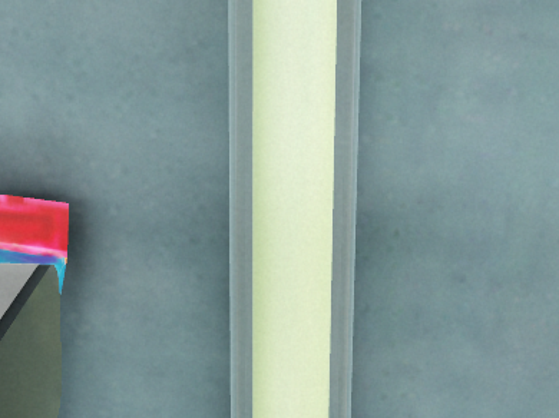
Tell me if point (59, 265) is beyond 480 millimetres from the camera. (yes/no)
No.
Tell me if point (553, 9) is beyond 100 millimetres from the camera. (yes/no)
Yes.
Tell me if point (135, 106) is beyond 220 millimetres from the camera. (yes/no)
Yes.
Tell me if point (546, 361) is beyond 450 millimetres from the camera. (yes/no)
No.
